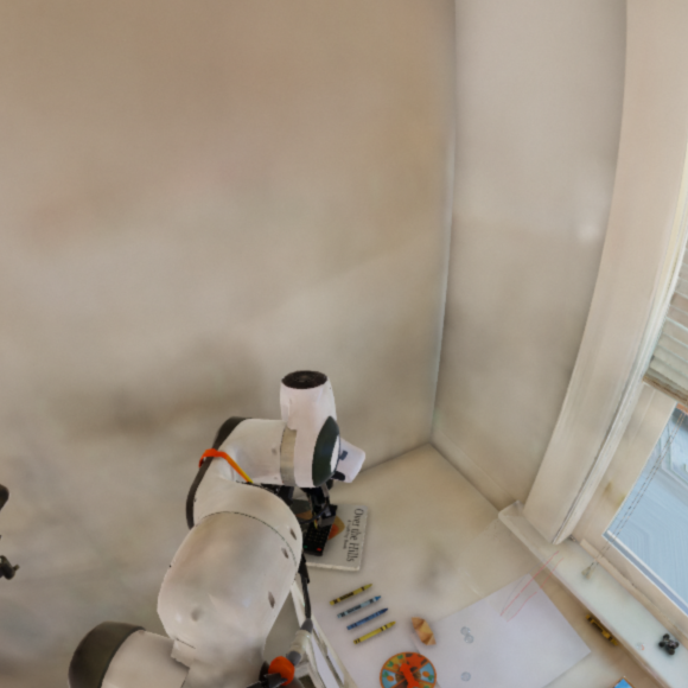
Is the distance from the camera to the round game spinner seen at column 405, row 671 greater than the distance to the spot at column 428, row 247? -> Nope
The spot at column 407, row 17 vs the spot at column 62, row 645: is the first one nearer the camera? -> Yep
The round game spinner seen at column 405, row 671 from the spot at column 147, row 501, distance (cm)? Round it. Tell me briefly. -> Roughly 57 centimeters.
Has the spot at column 330, row 510 got more than 50 centimeters of space between it and the camera? -> Yep
